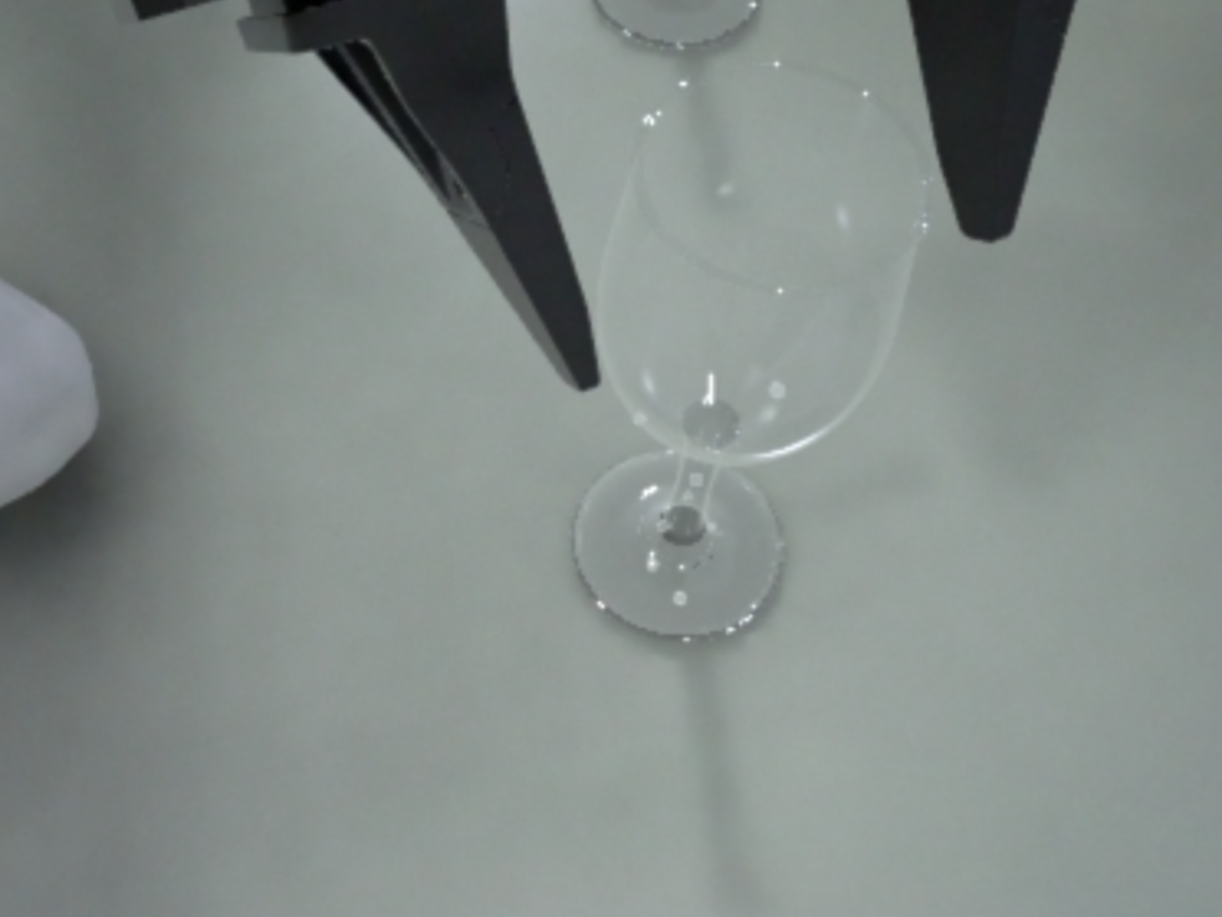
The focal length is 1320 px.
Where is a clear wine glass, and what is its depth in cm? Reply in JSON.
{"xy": [734, 182], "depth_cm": 26.4}
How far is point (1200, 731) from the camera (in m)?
0.331
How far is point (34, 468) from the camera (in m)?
0.313
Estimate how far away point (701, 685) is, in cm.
33.1
